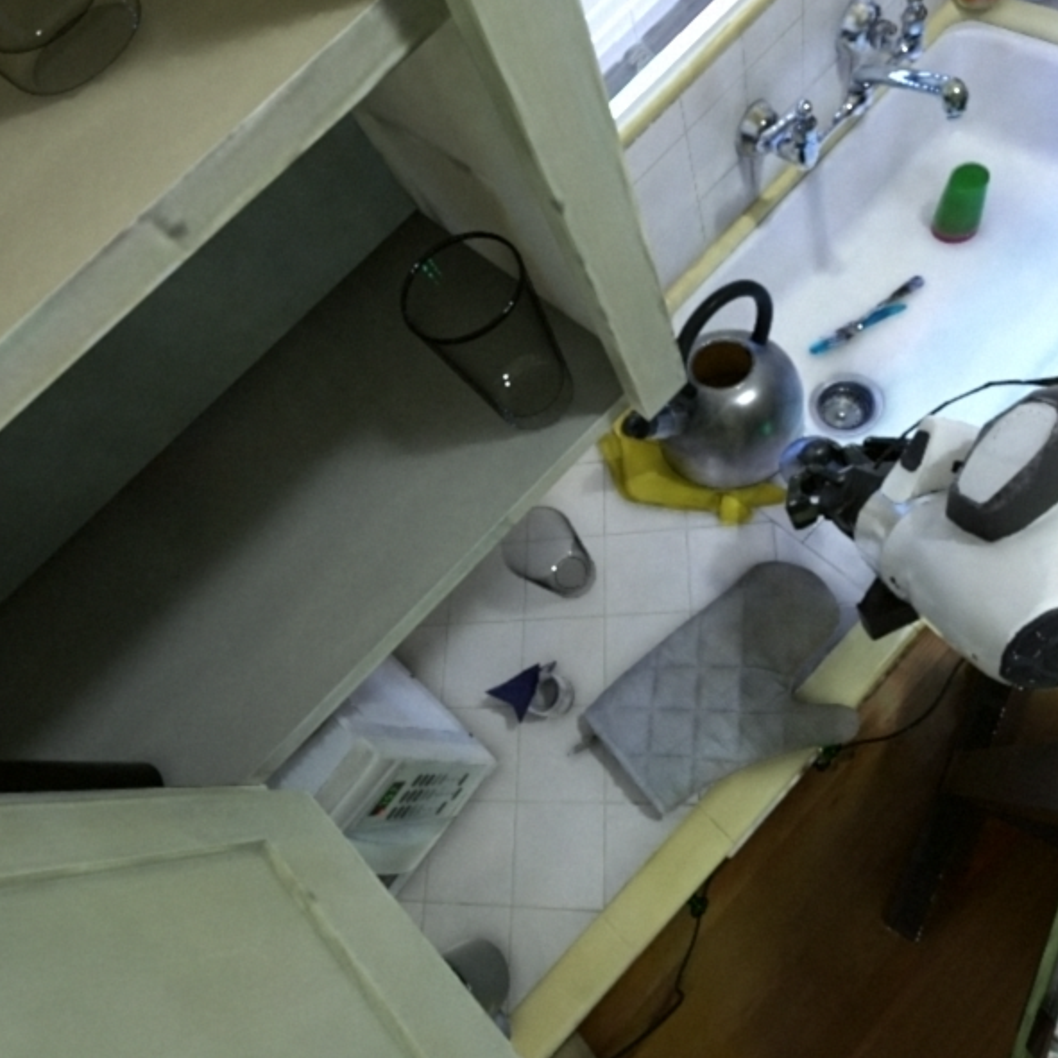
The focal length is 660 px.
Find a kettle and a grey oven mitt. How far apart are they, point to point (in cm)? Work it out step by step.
Kettle: pixel (754, 403), depth ≈ 74.0 cm
Grey oven mitt: pixel (724, 706), depth ≈ 71.9 cm
Difference in the image plane ≈ 33.6 cm
Depth difference = 74.0 - 71.9 = 2.1 cm
Total distance = √(difference in the image plane² + depth difference²) = √(33.6² + 2.1²) = 33.7 cm
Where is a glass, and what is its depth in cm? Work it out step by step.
Location: (462, 299)
Edge pixels: (424, 252), (572, 393)
Size in pixels = √((572 - 424)² + (393 - 252)²) = 204 px
Actual size ≈ 14.2 cm
Distance = focal length × actual size / size in pixels = 660 × 14.2 / 204 = 45.9 cm
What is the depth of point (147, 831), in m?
0.345
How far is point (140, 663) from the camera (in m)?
0.534
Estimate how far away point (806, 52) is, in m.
0.875
